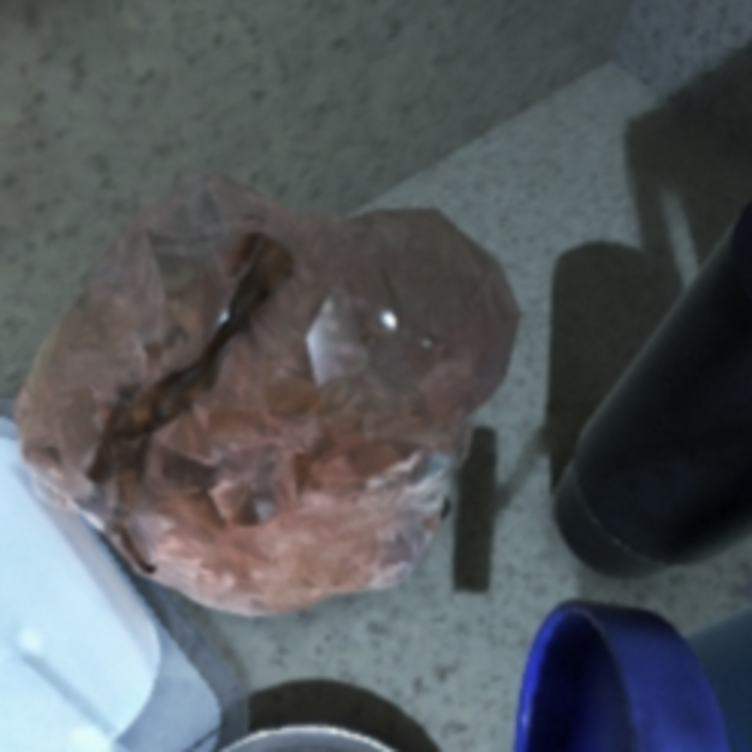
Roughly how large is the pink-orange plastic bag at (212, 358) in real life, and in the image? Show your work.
True size ≈ 15.0 cm
Opposite edges: (78, 298), (458, 469)
Size in the image = √((458 - 78)² + (469 - 298)²) = 417 px
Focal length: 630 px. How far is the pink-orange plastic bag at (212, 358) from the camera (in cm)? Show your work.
Depth = focal length × true size / size in the image = 630 × 15.0 / 417 = 22.7 cm
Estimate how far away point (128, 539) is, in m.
0.253
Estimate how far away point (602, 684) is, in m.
0.149
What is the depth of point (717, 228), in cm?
46.8
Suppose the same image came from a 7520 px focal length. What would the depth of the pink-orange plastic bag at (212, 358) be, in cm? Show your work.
Depth = focal length × true size / size in the image = 7520 × 15.0 / 417 = 270.5 cm
